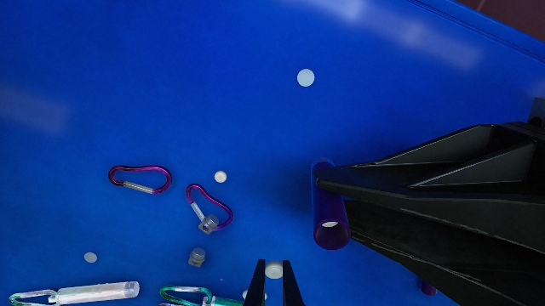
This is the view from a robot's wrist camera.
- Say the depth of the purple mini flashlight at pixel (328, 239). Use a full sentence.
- Along the camera's viewing axis, the purple mini flashlight at pixel (328, 239) is 11.7 cm out.
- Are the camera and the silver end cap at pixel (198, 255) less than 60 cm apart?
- Yep
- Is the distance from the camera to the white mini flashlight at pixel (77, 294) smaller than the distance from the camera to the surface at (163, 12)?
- Nope
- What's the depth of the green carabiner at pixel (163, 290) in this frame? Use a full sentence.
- From where the picture was taken, the green carabiner at pixel (163, 290) is about 27.6 cm away.
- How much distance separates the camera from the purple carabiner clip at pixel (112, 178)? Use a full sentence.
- The range from the camera to the purple carabiner clip at pixel (112, 178) is 24.0 cm.
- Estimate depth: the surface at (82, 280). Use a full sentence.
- The camera depth at the surface at (82, 280) is 27.4 cm.
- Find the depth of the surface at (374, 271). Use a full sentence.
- In this image, the depth of the surface at (374, 271) is roughly 28.4 cm.
